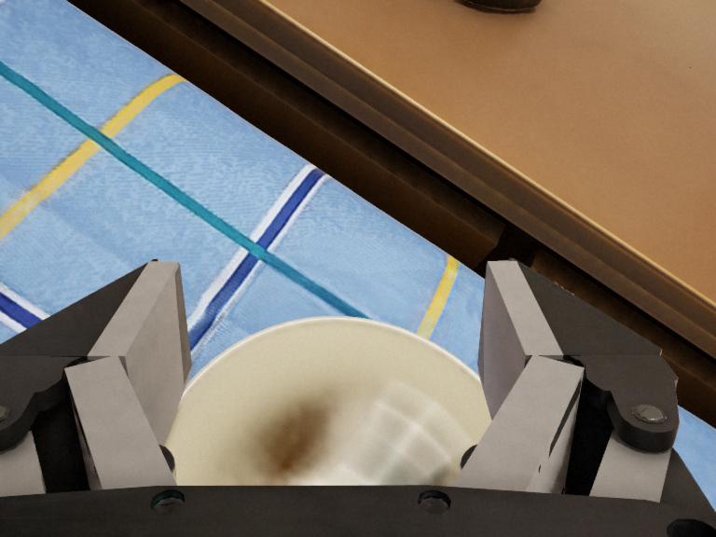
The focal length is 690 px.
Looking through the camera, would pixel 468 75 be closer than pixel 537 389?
No

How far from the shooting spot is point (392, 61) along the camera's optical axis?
0.323 meters

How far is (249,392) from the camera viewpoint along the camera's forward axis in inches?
8.98

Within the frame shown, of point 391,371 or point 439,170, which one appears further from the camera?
point 439,170

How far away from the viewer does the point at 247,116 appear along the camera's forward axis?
0.368m

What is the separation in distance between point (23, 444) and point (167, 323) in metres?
0.041

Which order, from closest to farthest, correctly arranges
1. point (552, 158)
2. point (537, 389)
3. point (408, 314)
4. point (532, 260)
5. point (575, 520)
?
point (575, 520)
point (537, 389)
point (408, 314)
point (552, 158)
point (532, 260)

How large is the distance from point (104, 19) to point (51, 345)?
30.0 cm

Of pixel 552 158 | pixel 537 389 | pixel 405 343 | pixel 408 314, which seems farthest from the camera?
pixel 552 158

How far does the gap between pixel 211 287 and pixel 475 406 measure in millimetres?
116

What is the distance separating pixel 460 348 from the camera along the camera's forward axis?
309mm

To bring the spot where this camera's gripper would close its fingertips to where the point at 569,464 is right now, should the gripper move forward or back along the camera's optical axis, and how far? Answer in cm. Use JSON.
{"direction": "back", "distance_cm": 3.7}

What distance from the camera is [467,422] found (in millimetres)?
241

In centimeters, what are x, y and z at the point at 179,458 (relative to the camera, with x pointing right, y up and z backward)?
(-5.4, -5.7, -20.8)

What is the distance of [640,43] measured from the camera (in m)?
0.423

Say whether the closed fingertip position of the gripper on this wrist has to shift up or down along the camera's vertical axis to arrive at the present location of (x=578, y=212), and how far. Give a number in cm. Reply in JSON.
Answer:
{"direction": "up", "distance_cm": 3.4}

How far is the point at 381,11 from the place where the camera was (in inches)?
13.37

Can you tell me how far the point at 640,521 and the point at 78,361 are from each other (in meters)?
0.086

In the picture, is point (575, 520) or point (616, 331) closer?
point (575, 520)

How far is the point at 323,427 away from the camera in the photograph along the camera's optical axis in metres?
0.247

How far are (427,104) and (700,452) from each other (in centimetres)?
21.0

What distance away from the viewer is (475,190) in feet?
1.095

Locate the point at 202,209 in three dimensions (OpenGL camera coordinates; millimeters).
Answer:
(-67, 25, -298)

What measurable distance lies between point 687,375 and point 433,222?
15.5cm

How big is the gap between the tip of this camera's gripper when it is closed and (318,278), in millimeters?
149

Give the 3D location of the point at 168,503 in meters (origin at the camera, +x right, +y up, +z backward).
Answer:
(-0.017, -0.022, -0.064)

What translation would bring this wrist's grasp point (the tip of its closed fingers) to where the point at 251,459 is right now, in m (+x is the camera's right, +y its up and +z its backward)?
(-0.031, -0.056, -0.080)
